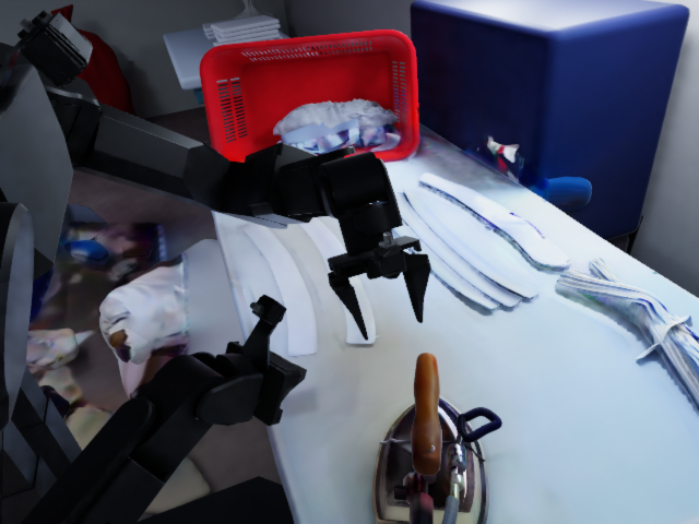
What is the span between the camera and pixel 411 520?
53.2 cm

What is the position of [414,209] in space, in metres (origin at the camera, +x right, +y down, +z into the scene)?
(0.150, -0.122, 1.201)

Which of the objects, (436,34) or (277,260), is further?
(436,34)

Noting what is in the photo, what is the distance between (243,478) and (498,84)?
1.290 metres

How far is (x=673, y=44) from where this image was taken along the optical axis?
1.155 meters

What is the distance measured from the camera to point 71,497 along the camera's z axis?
456 mm

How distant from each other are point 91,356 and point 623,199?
6.367ft

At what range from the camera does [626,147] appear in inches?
49.74

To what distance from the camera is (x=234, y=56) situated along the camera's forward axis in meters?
1.469

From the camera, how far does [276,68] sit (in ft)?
5.261

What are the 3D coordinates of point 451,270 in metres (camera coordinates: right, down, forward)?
(0.196, 0.016, 0.999)

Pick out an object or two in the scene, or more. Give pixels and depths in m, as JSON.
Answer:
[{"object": "red plastic basket", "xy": [280, 80], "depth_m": 1.614}]

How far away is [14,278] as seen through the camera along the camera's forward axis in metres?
0.288

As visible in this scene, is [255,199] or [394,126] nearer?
[255,199]

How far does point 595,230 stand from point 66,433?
1274 millimetres

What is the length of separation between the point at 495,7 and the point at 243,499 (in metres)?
1.356

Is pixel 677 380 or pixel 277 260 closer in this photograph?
pixel 677 380

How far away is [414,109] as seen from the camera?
1.407 m
